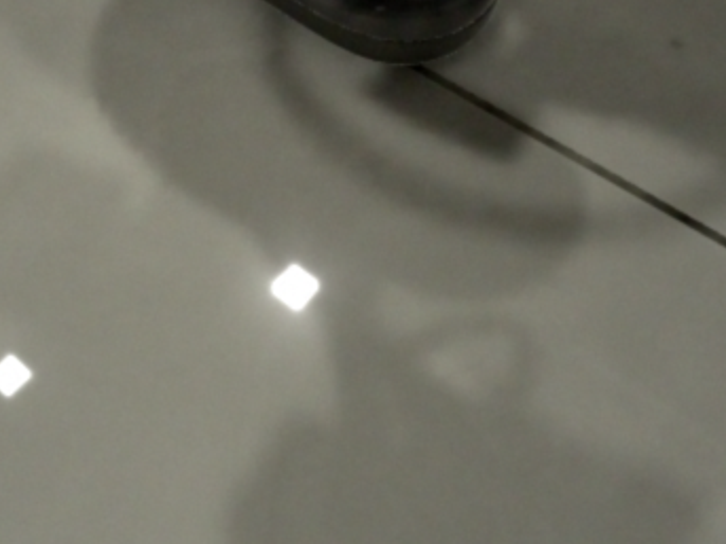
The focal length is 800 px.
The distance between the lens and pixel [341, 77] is 12.1 in.
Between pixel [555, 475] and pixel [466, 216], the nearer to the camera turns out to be pixel [555, 475].
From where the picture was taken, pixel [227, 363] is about 9.8 in away.
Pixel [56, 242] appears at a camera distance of 10.5 in.
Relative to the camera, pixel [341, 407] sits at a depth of 9.6 in.
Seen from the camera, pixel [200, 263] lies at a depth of 10.4 in.
